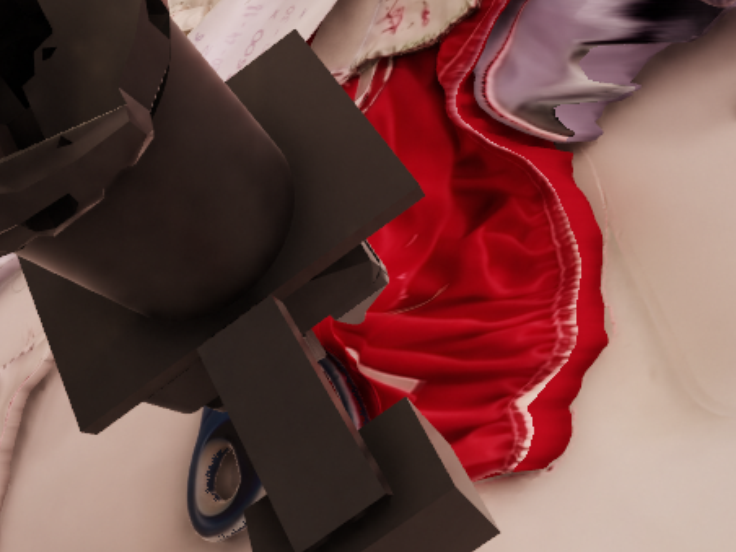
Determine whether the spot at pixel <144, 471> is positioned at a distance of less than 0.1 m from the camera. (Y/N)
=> N.
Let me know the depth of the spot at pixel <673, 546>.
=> Around 0.202 m.
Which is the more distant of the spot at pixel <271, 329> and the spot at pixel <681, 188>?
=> The spot at pixel <681, 188>.
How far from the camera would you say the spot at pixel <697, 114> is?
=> Around 0.288 m.
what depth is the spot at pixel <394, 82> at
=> Around 0.323 m.
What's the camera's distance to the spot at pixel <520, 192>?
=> Around 0.292 m.
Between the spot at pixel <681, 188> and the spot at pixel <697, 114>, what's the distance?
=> Around 0.041 m.
